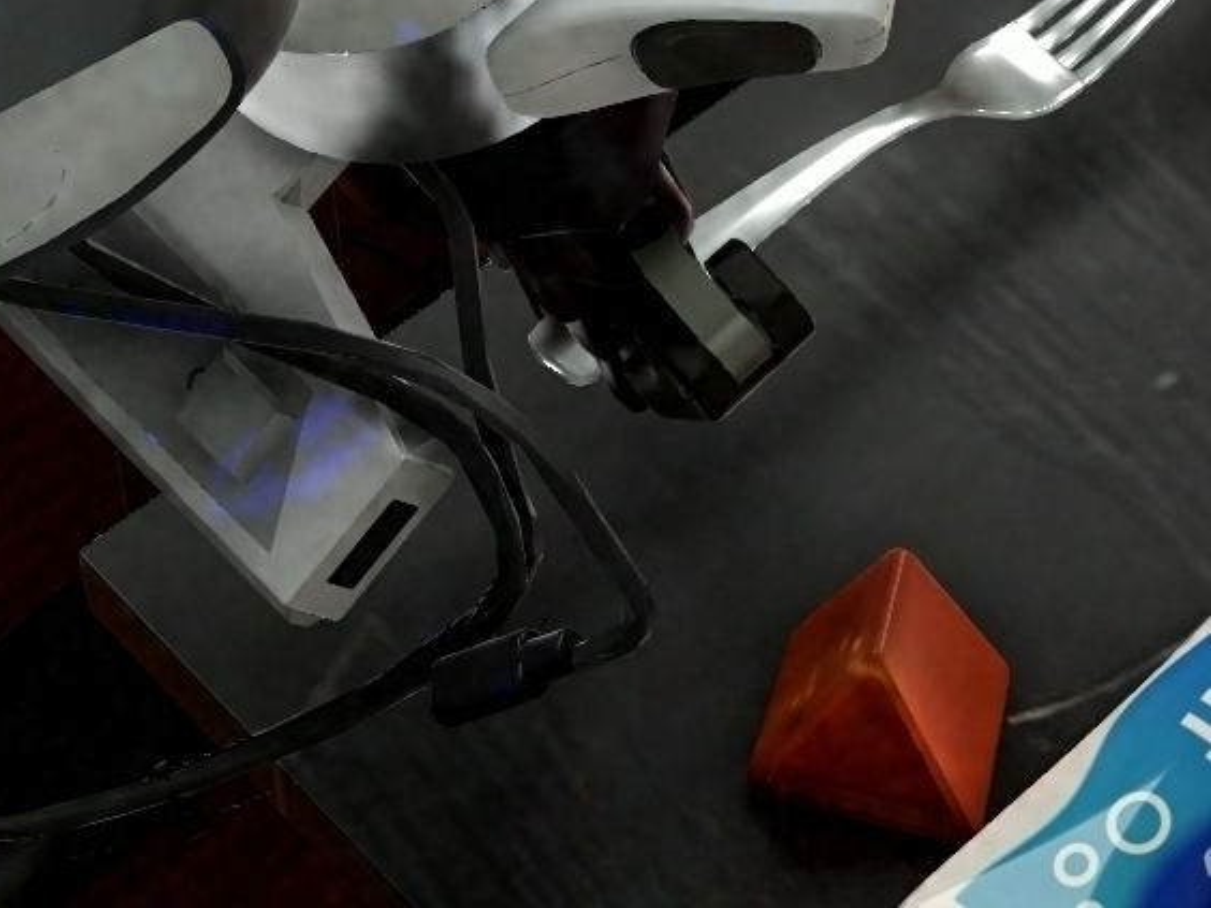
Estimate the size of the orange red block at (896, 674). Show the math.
Real size ≈ 5.2 cm
Edge pixels: (860, 819), (923, 567)
Size in pixels = sqrt((923 - 860)^2 + (819 - 567)^2) = 260 px
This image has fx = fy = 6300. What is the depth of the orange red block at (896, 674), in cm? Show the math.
Distance from the camera = focal length * real size / size in pixels = 6300 * 5.2 / 260 = 126.0 cm
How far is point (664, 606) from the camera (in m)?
1.285
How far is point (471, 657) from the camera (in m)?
1.069
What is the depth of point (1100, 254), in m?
1.327
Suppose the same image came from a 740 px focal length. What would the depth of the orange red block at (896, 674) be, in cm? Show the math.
Distance from the camera = focal length * real size / size in pixels = 740 * 5.2 / 260 = 14.8 cm
